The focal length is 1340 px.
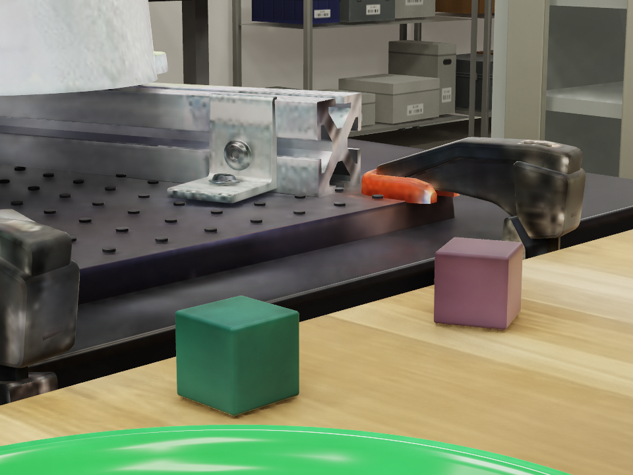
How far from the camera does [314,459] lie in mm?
243

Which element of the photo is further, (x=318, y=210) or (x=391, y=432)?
(x=318, y=210)

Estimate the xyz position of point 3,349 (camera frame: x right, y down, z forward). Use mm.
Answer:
(-91, 32, 392)

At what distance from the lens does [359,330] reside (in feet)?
1.48

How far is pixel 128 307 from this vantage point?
479 mm

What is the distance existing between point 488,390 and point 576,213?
20.3 cm

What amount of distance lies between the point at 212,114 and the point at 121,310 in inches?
6.78

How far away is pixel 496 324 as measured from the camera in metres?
0.45

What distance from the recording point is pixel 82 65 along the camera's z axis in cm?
55.8

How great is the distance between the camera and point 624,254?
0.56m

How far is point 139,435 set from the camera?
246 millimetres

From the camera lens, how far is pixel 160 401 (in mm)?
382

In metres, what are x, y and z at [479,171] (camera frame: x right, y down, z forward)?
(0.072, -0.029, 0.592)

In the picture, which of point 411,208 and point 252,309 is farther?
point 411,208

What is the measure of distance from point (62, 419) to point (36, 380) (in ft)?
0.11

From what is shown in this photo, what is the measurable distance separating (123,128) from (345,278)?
0.20 metres

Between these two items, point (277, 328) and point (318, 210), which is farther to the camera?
point (318, 210)
